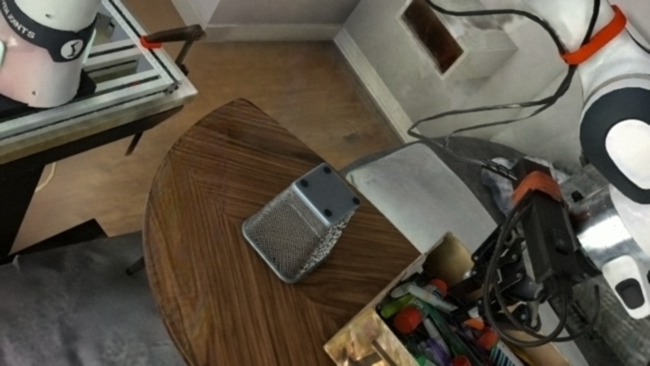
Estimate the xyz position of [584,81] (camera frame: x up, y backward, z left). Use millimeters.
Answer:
(109, -724, -281)

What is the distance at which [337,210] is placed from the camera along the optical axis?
768mm

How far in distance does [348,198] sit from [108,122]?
51.1 centimetres

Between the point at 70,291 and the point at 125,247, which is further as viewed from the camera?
the point at 125,247

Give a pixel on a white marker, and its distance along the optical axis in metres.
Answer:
[427, 295], 0.787 metres

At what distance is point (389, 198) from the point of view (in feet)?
4.416

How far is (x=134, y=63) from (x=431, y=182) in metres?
0.657

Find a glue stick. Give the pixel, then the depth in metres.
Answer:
(504, 357), 0.823 metres

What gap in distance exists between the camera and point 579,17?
2.269 feet

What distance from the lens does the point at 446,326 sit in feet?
2.613

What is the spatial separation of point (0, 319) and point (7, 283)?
7.8 centimetres

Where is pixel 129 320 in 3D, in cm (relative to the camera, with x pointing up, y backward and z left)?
(-24.3, -118.5, 34.7)

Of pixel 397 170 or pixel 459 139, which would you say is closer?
pixel 397 170

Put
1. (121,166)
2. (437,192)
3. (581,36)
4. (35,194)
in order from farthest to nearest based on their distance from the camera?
(121,166) → (35,194) → (437,192) → (581,36)

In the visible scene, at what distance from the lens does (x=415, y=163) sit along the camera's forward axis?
1476mm

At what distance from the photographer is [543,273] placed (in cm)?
61.7

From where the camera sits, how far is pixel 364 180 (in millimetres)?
1358

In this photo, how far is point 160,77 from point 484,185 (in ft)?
4.159

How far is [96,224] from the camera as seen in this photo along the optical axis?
151.3 centimetres
